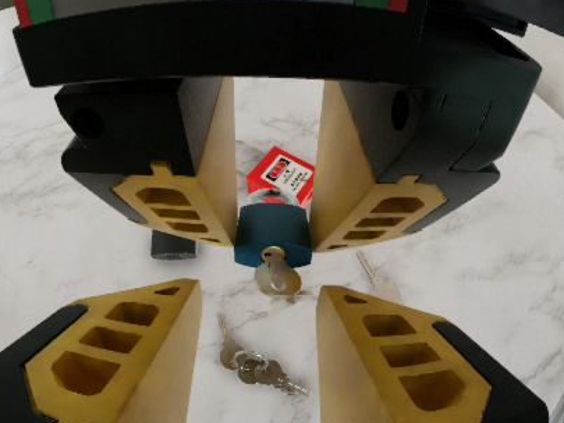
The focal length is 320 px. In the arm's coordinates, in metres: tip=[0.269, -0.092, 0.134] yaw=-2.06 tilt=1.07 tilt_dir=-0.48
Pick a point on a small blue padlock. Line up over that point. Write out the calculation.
Small blue padlock: pixel (255, 221)
Going straight down, the gripper lands at: (259, 337)
Offset right in the image ~ -0.003 m
Offset up in the image ~ 0.022 m
Image right, in the arm's axes = (cos(yaw), sin(yaw)) = (cos(-2.06), sin(-2.06)) = (-0.470, -0.883)
Image up, in the arm's axes = (-sin(yaw), cos(yaw)) = (0.883, -0.470)
Move = offset right * image right + offset up * image up = -0.003 * (-0.470, -0.883) + 0.022 * (0.883, -0.470) = (0.021, -0.008) m
Target = tip + move = (0.269, -0.092) + (0.021, -0.008) = (0.290, -0.100) m
Length of the move = sqrt(0.021**2 + (-0.008)**2) = 0.022 m
Lined up already (within 0.02 m)? 0.022 >= 0.02, so no
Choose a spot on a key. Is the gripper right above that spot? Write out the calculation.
Key: pixel (378, 284)
Going straight down, the gripper lands at: (259, 337)
Offset right in the image ~ 0.080 m
Offset up in the image ~ 0.036 m
Image right, in the arm's axes = (cos(yaw), sin(yaw)) = (cos(-2.06), sin(-2.06)) = (-0.470, -0.883)
Image up, in the arm's axes = (-sin(yaw), cos(yaw)) = (0.883, -0.470)
Move = offset right * image right + offset up * image up = 0.080 * (-0.470, -0.883) + 0.036 * (0.883, -0.470) = (-0.006, -0.088) m
Target = tip + move = (0.269, -0.092) + (-0.006, -0.088) = (0.263, -0.180) m
Length of the move = sqrt((-0.006)**2 + (-0.088)**2) = 0.088 m
Lined up (within 0.02 m)? 0.088 >= 0.02, so no
